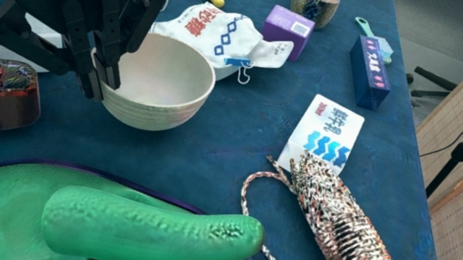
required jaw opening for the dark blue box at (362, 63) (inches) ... 2.1
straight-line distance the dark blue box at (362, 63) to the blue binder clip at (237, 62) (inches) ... 8.7
